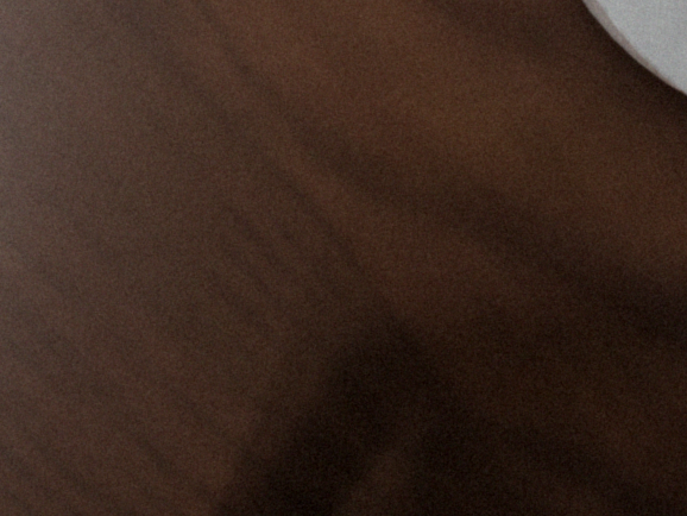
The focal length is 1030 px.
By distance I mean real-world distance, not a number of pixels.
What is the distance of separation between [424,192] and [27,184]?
0.049 metres

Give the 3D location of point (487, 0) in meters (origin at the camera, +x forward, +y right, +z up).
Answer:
(0.120, 0.017, 0.029)

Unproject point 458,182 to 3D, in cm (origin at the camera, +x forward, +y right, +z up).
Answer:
(12.7, 1.4, 0.9)

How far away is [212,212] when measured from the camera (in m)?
0.128

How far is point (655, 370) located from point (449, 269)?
3.1cm

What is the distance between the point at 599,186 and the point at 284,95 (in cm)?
4.0

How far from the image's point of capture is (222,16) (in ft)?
0.393

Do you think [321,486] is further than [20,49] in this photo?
Yes

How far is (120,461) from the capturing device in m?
0.139

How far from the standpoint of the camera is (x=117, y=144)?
12.4 centimetres

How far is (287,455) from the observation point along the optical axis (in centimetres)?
14.0

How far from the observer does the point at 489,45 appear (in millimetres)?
122

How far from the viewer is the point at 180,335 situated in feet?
0.437

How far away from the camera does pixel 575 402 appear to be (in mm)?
138

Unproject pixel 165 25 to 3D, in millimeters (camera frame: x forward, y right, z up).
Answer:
(120, -21, 27)

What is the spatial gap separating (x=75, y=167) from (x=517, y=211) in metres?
0.055

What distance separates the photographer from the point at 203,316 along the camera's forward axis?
0.132 metres

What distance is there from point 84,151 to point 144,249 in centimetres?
1.4
